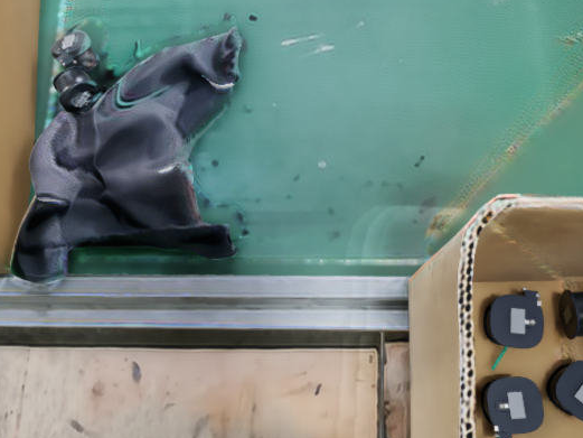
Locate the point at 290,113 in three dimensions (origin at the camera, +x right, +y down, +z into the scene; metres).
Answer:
(-0.001, -0.092, 0.499)

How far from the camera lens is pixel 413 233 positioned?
0.466 metres

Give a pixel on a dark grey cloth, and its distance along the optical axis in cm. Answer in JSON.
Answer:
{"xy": [141, 147], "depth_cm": 45.3}

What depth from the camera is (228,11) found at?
0.530 meters

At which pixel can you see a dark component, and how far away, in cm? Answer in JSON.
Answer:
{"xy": [513, 398], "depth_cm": 36.6}

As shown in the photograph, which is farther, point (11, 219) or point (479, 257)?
point (11, 219)

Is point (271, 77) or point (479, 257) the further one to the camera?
point (271, 77)

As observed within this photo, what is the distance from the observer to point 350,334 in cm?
43.6

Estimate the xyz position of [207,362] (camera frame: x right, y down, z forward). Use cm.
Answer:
(-6.4, 10.9, 43.2)

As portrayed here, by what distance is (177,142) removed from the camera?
46.2 centimetres

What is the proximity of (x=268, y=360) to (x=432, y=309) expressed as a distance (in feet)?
0.533

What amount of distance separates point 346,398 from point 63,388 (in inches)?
8.45

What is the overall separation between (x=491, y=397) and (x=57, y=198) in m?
0.342

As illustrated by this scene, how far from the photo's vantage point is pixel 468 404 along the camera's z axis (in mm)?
239

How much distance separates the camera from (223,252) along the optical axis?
437mm

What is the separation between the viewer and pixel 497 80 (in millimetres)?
504

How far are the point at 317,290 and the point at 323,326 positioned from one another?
27 mm

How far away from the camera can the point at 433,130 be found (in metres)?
0.492
